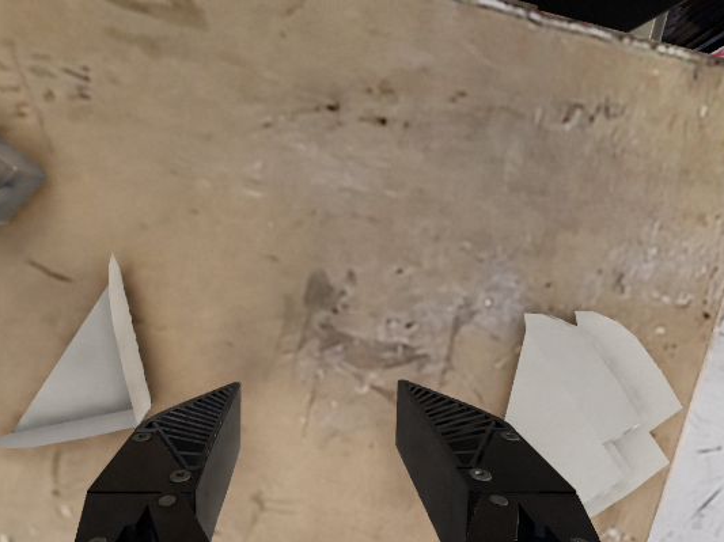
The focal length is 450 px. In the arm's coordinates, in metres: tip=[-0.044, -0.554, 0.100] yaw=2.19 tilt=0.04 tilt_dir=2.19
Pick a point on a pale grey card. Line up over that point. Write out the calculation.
Pale grey card: at (116, 394)
Spot straight below the gripper: (313, 386)
Gap right in the picture ≈ -0.087 m
Gap up in the picture ≈ -0.002 m
Picture right, in the arm's axes = (cos(yaw), sin(yaw)) = (cos(2.19), sin(2.19)) = (-0.580, 0.814)
Picture up, in the arm's axes = (-sin(yaw), cos(yaw)) = (-0.814, -0.580)
Move = gap right × picture right + gap up × picture up = -0.087 × (-0.580, 0.814) + (-0.002) × (-0.814, -0.580) = (0.052, -0.070) m
Goal = tip + move = (-0.044, -0.554) + (0.052, -0.070) = (0.008, -0.624) m
Length of the move = √(0.052² + (-0.070)²) = 0.087 m
Already lined up (within 0.02 m)? 0.087 ≥ 0.02, so no
